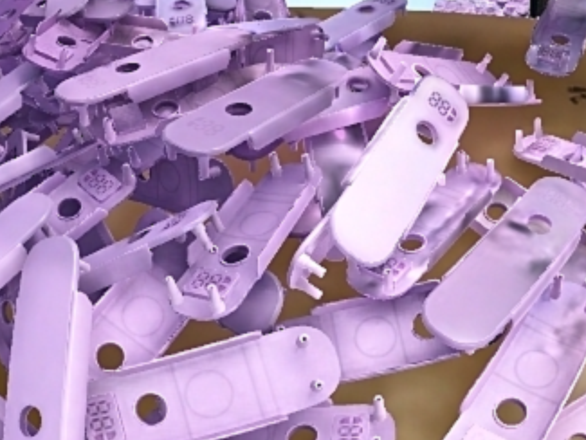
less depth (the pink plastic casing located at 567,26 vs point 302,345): Point 302,345.
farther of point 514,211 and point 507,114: Point 507,114.
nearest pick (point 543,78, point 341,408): Point 341,408.
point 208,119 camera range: 200 millimeters.
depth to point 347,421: 190 millimeters.
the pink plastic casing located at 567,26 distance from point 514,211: 149 millimeters.
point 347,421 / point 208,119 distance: 119 millimeters.
